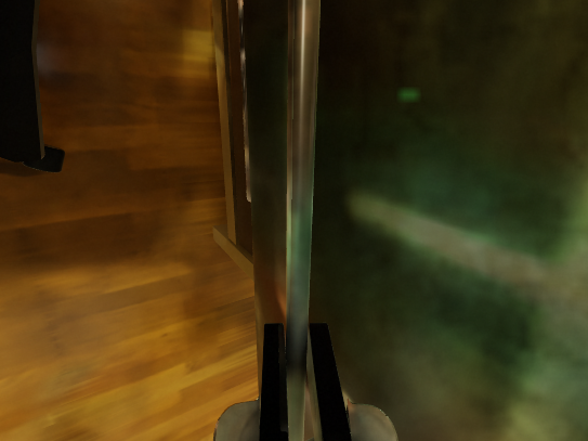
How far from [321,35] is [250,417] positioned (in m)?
0.132

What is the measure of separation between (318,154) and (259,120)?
0.060 meters

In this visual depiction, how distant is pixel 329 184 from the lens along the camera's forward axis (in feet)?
0.396

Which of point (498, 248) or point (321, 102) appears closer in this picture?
point (498, 248)

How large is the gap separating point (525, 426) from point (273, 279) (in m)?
0.132

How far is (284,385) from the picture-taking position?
79 millimetres

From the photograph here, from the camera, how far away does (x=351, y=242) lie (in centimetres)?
11.5

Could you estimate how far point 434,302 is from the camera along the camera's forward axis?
8.8cm

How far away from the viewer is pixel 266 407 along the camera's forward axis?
0.240 ft

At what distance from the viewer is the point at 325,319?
0.458 ft

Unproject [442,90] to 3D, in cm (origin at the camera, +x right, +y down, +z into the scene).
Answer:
(3.8, -3.4, 7.7)

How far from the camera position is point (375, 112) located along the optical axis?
0.313 feet

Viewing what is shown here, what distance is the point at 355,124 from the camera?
4.06 inches

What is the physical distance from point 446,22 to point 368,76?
0.026 m

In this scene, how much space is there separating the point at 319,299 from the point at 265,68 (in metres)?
0.124

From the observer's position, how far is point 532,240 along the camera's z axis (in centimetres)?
6.6

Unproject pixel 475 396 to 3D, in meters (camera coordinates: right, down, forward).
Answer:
(0.050, 0.049, 0.082)

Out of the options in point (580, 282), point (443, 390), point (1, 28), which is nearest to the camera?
point (580, 282)

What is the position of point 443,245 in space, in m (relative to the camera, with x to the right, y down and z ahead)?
(0.041, 0.007, 0.083)

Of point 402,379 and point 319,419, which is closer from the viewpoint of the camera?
point 319,419

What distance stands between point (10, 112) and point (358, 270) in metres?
0.701

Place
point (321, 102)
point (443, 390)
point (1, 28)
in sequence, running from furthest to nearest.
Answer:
1. point (1, 28)
2. point (321, 102)
3. point (443, 390)

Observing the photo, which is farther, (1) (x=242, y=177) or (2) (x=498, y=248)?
(1) (x=242, y=177)
